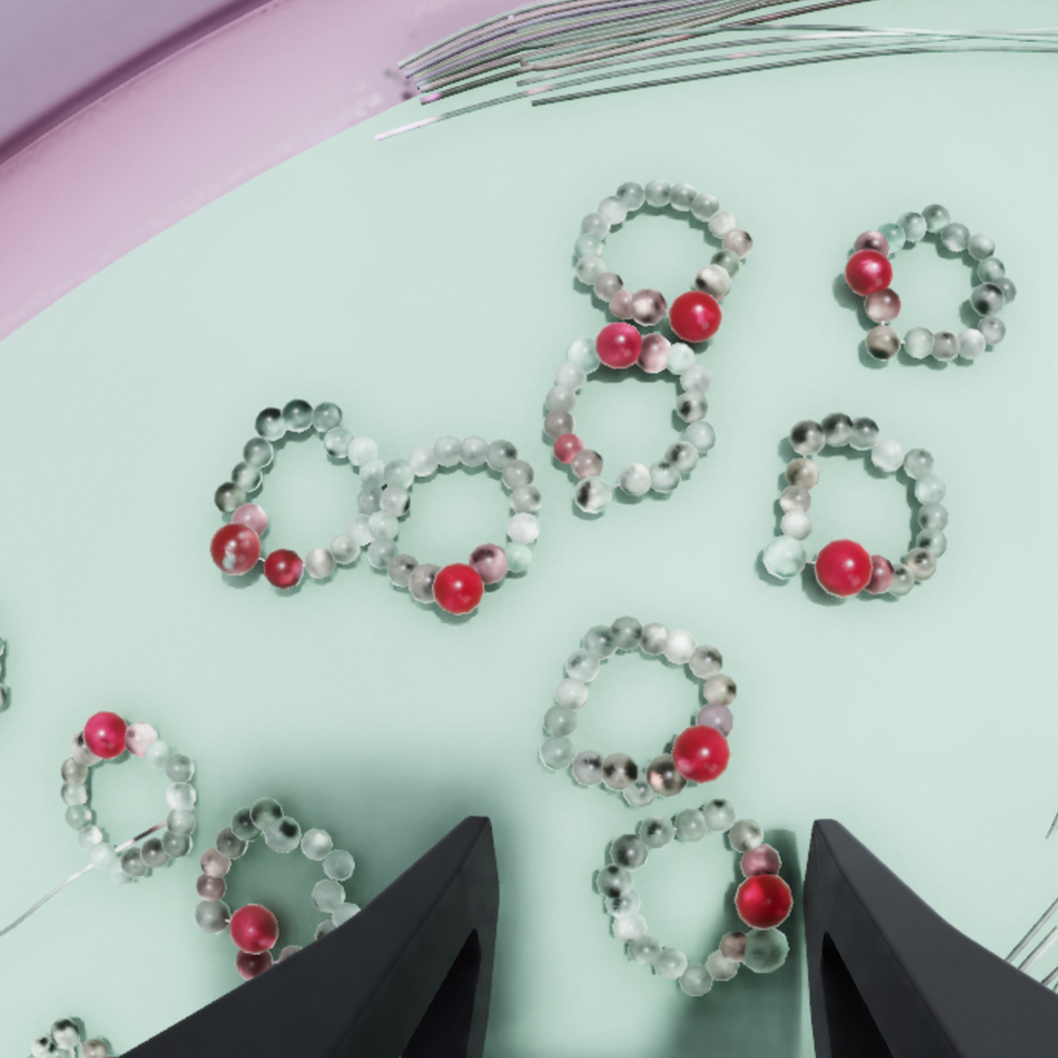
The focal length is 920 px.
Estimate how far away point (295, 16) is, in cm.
14.3
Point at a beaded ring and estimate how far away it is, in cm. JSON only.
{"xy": [768, 946], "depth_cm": 11.9}
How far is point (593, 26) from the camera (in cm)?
13.7
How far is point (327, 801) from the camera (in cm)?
13.0
